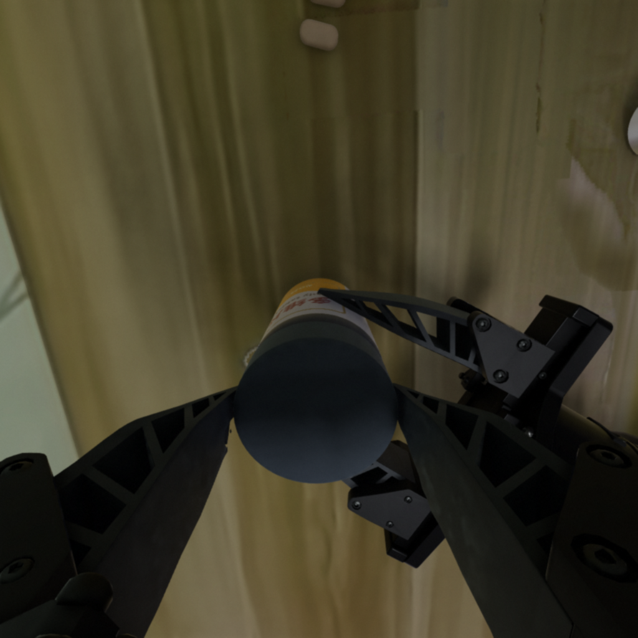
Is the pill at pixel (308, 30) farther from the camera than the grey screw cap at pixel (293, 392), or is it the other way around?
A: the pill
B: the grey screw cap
A: the pill
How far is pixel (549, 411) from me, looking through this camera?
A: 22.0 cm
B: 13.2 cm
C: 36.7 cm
B: 13.2 cm
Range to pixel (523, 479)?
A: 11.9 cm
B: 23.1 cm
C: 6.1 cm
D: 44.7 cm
C: 6.1 cm
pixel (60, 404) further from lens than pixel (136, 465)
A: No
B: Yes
B: Yes
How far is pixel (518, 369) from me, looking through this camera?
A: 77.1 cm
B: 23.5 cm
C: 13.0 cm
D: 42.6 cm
C: 13.0 cm
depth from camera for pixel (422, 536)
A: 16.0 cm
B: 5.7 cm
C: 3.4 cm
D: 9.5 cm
A: 16.0 cm
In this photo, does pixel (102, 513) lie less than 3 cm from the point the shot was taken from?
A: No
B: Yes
A: No
